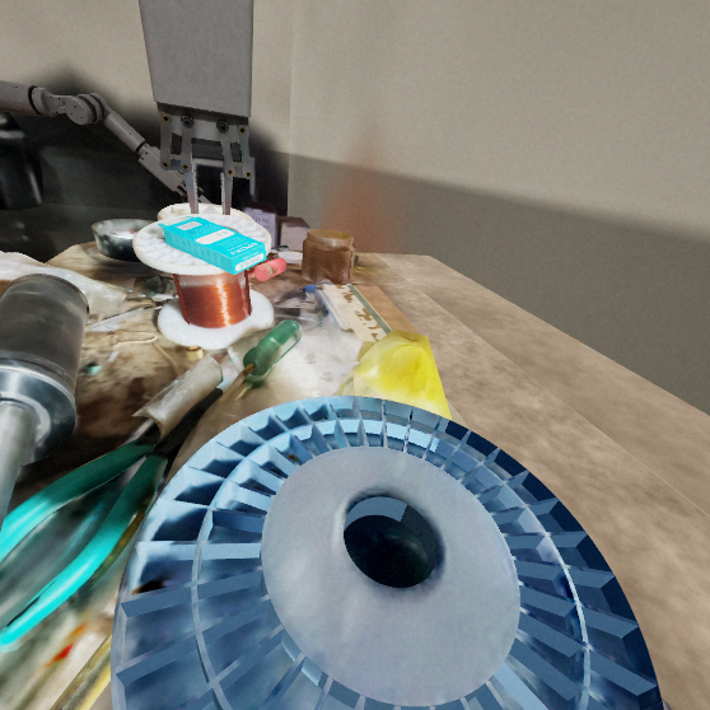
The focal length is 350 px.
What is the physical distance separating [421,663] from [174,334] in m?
0.369

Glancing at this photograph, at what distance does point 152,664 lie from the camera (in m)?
0.069

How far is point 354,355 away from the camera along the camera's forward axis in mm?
357

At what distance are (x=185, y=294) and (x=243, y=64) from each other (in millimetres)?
233

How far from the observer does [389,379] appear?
0.222 meters

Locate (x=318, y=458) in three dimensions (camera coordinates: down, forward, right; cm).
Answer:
(3.6, 12.0, -1.3)

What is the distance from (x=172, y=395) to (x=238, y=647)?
0.215 m

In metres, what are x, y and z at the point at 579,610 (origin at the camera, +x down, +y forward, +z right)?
(0.066, 0.092, 0.058)

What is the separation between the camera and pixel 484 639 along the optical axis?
0.267ft

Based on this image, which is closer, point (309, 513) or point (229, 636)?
point (229, 636)

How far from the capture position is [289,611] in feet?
0.259

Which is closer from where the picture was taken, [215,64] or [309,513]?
[309,513]

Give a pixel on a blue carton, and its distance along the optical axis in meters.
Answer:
(206, 236), 0.319 meters

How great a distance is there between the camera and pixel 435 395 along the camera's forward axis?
23.1cm

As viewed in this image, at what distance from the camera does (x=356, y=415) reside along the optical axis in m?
0.148

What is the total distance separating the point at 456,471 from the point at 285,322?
228 millimetres

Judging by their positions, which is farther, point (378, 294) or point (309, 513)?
point (378, 294)

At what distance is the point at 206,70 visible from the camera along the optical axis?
348 mm

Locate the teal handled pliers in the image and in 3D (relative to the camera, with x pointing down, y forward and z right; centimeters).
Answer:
(60, 494), at (7.1, 17.6, -15.0)
